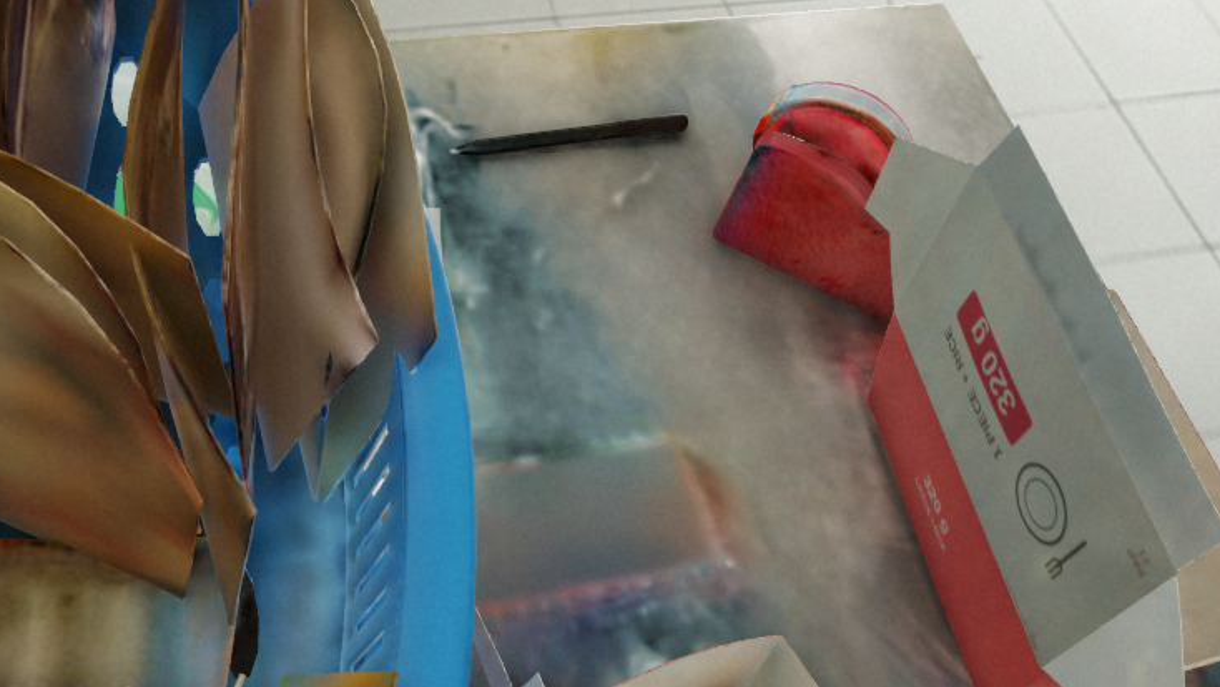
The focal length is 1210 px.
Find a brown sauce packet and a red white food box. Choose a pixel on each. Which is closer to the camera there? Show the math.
Brown sauce packet: at (55, 47), depth ≈ 23.1 cm
Red white food box: at (1117, 593), depth ≈ 41.9 cm
Compare the depths: 23.1 < 41.9
Closer to the camera: brown sauce packet
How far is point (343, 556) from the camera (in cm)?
22.0
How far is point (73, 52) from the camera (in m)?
0.239
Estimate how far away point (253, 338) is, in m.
0.209
